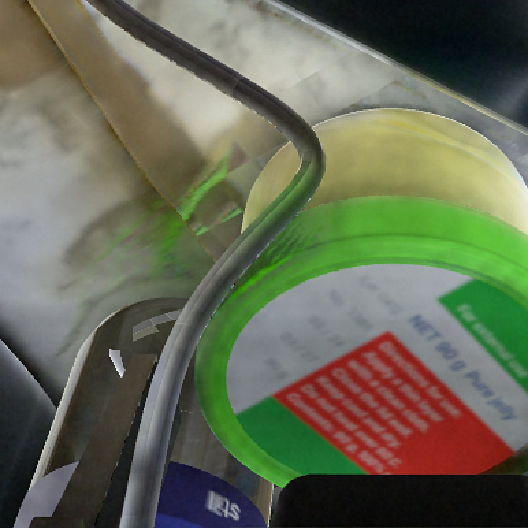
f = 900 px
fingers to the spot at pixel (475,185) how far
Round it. About 4 centimetres
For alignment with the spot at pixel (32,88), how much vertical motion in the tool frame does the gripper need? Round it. 4 centimetres up
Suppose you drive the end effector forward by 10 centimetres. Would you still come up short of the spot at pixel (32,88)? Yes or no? No
